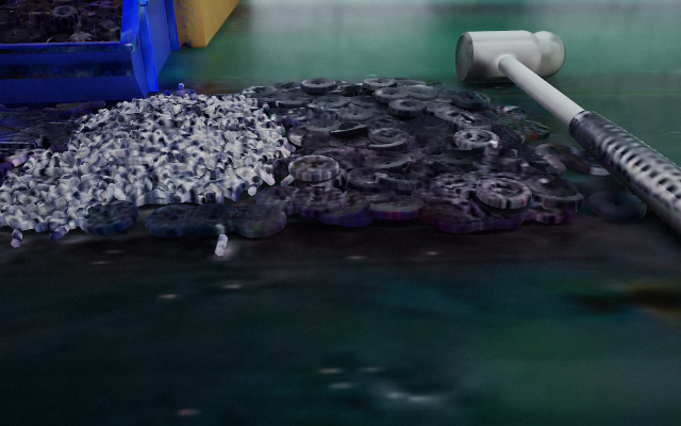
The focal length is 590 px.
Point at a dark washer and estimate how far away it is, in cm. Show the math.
Location: (412, 103)
Endpoints: (388, 107), (427, 107)
Size in the image = 427 - 388 = 39 px
Physical size ≈ 2.0 cm
Distance = focal length · physical size / size in the image = 590 · 2.0 / 39 = 30.3 cm
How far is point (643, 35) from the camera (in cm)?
49.3
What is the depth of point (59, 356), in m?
0.15
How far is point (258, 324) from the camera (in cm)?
16.6
